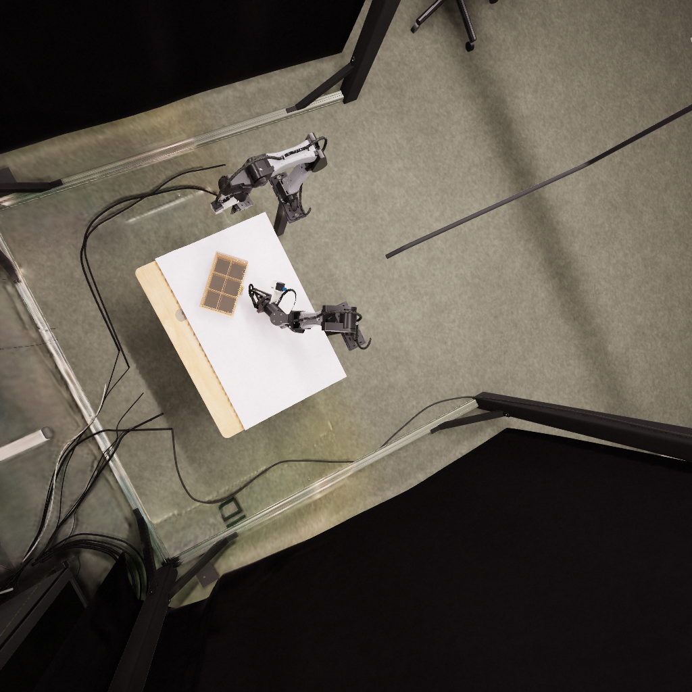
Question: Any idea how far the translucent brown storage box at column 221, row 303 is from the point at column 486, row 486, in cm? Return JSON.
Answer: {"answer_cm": 143}

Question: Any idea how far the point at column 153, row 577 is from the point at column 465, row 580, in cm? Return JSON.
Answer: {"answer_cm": 149}

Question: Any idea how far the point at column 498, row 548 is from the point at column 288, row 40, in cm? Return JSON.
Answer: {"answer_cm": 245}

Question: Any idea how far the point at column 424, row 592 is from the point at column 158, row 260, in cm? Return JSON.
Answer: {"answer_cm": 162}

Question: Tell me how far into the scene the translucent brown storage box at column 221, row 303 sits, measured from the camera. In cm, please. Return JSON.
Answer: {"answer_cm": 181}

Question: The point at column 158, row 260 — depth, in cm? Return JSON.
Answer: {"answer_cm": 186}

